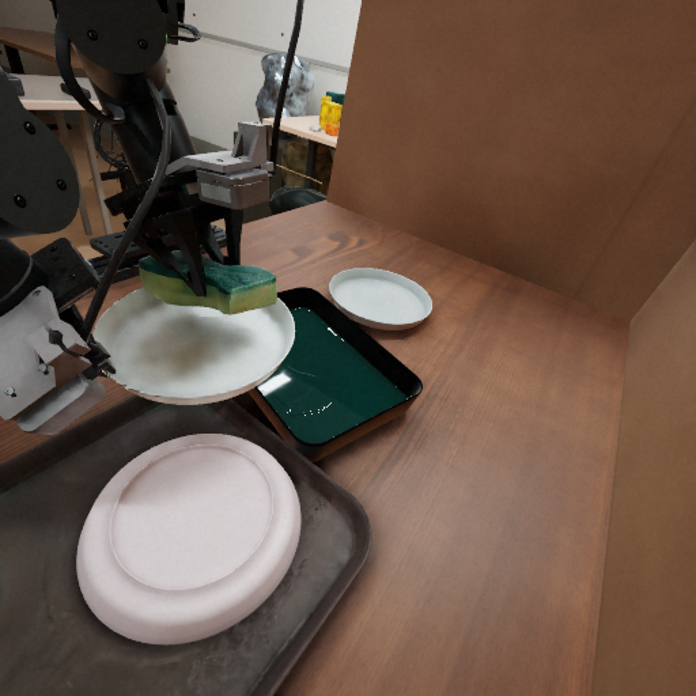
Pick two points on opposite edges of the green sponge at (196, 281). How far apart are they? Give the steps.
Actual size ≈ 12.9 cm
Edges: (140, 271), (277, 296)
Size in pixels = √((277 − 140)² + (296 − 271)²) = 139 px
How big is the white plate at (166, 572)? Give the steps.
Actual size ≈ 16.9 cm
Edges: (119, 471), (256, 608)
Size in pixels = √((256 − 119)² + (608 − 471)²) = 194 px
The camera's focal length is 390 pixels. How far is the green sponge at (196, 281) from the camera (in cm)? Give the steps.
Distance = focal length × actual size / size in pixels = 390 × 12.9 / 139 = 36.2 cm
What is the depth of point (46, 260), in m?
0.279
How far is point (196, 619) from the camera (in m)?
0.281
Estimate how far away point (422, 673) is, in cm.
29.6
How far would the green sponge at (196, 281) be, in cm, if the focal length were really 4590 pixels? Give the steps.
Distance = focal length × actual size / size in pixels = 4590 × 12.9 / 139 = 426.0 cm
